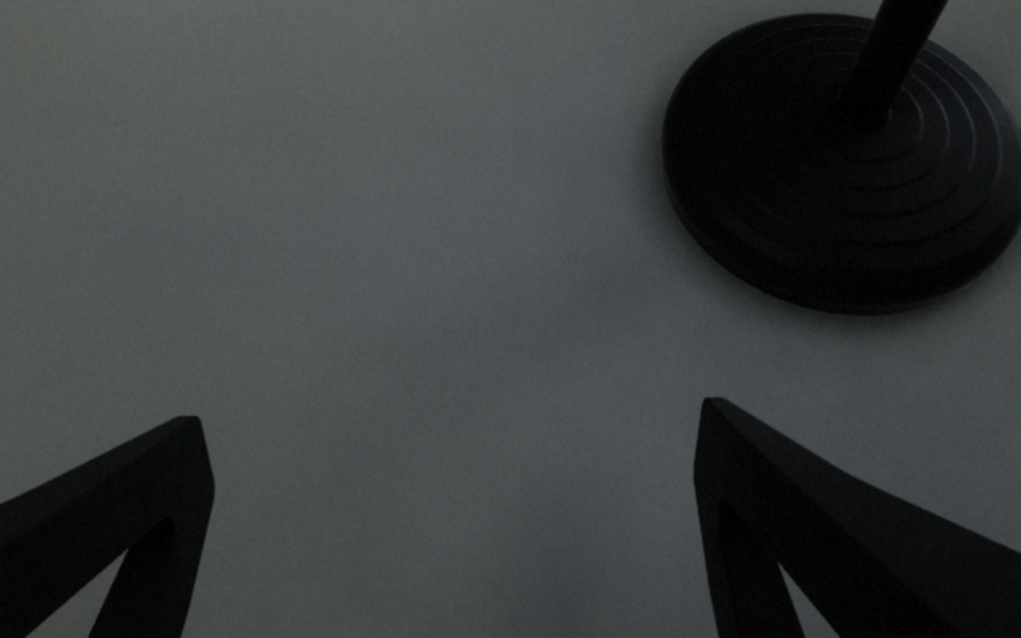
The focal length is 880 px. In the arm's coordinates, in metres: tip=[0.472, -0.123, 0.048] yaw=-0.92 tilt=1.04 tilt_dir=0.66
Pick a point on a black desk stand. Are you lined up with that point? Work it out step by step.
Black desk stand: pixel (890, 170)
Going straight down, the gripper lands at: (480, 600)
Gap right in the image ≈ 0.118 m
Gap up in the image ≈ 0.116 m
Image right, in the arm's axes = (cos(yaw), sin(yaw)) = (cos(-0.92), sin(-0.92)) = (0.606, -0.796)
Image up, in the arm's axes = (-sin(yaw), cos(yaw)) = (0.796, 0.606)
Move = gap right · image right + gap up · image up = 0.118 · (0.606, -0.796) + 0.116 · (0.796, 0.606) = (0.164, -0.024) m
Target = tip + move = (0.472, -0.123) + (0.164, -0.024) = (0.636, -0.147) m
Distance to move = √(0.164² + (-0.024)²) = 0.166 m
Lined up (within 0.02 m)? 0.166 ≥ 0.02, so no
